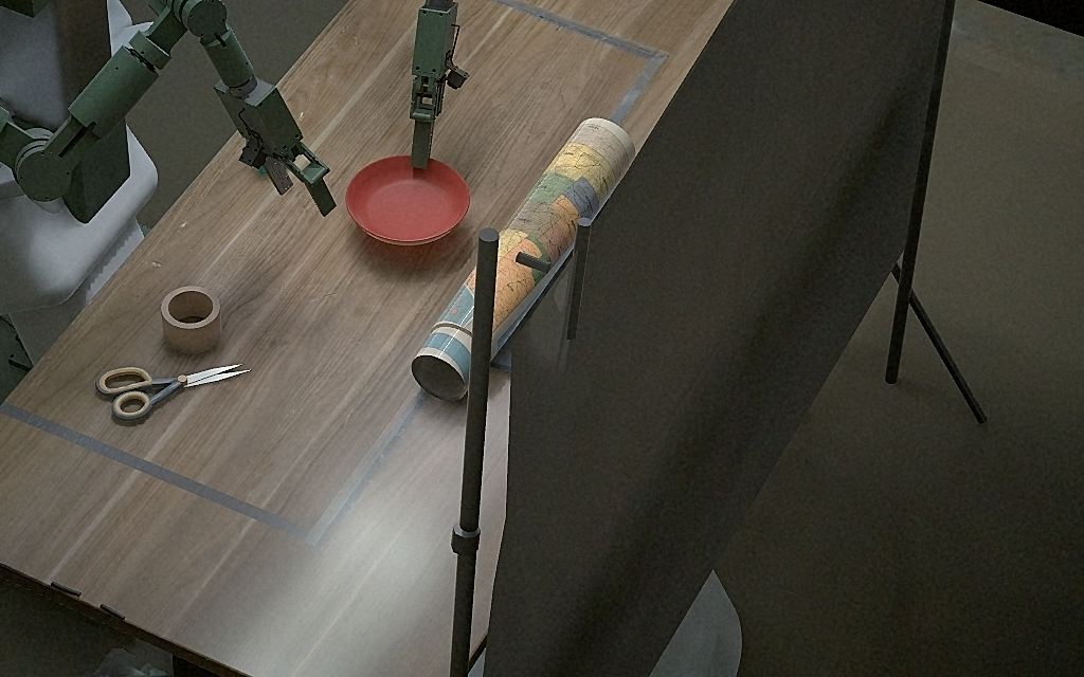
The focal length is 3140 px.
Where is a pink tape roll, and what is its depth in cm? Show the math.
Location: (199, 332)
Edges: (188, 285), (194, 353)
Size in pixels = √((194 - 188)² + (353 - 285)²) = 68 px
Real size ≈ 9.3 cm
Distance = focal length · real size / size in pixels = 3140 · 9.3 / 68 = 429.4 cm
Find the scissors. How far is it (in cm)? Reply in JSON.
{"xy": [212, 373], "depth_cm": 418.1}
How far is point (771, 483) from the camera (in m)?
5.226
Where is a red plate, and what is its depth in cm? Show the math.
Location: (395, 193)
Edges: (345, 200), (469, 200)
Size in pixels = 469 - 345 = 124 px
Real size ≈ 17.2 cm
Distance = focal length · real size / size in pixels = 3140 · 17.2 / 124 = 435.5 cm
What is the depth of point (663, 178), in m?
3.627
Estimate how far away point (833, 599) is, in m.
5.066
